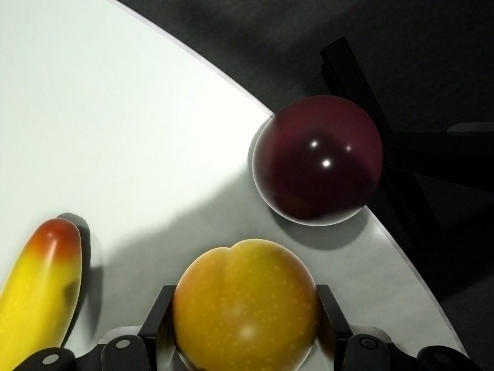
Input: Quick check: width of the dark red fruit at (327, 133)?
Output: The real-world width of the dark red fruit at (327, 133) is close to 4.9 centimeters.
